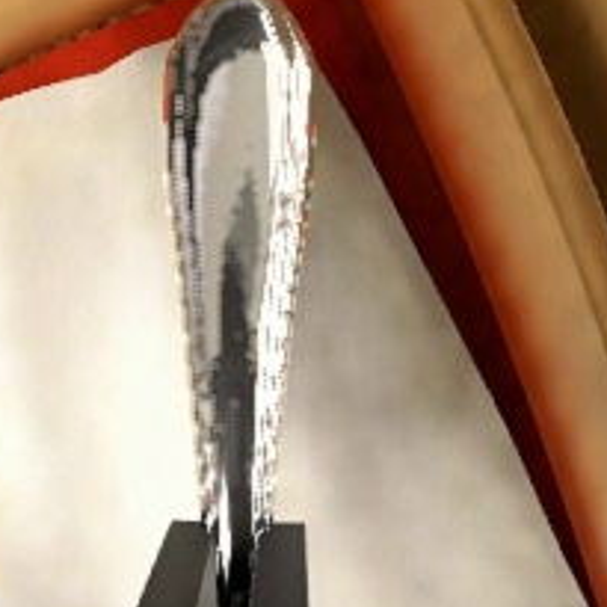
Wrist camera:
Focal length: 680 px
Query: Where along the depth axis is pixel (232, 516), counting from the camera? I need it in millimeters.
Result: Close to 91 millimeters.
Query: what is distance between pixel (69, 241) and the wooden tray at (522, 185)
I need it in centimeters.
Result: roughly 8.6 centimeters
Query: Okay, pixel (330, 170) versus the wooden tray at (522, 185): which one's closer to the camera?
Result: the wooden tray at (522, 185)
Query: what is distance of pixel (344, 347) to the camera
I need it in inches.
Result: That's 5.2 inches.
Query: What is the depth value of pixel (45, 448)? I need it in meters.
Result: 0.134 meters from the camera.
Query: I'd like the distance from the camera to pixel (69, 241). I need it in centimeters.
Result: The camera is 12.9 centimeters from pixel (69, 241).
